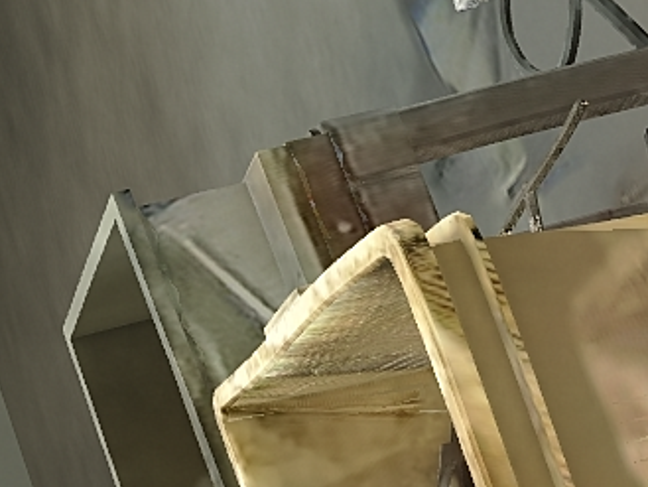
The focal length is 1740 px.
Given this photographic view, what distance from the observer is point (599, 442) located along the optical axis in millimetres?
772

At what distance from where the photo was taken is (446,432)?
1.080m

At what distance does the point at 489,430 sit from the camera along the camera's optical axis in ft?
2.435

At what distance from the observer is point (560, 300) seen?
2.596 feet

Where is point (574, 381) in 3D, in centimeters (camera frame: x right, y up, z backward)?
(11.3, -6.2, -77.9)

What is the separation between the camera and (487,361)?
76.6cm

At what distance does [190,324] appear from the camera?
142.7 cm

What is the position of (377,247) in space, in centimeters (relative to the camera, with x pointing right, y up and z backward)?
(2.4, -0.2, -77.8)

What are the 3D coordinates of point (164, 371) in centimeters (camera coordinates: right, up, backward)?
(-15.5, -12.6, -172.1)

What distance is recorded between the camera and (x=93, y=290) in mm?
1599

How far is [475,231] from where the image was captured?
77.4cm

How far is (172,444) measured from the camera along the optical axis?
5.560ft
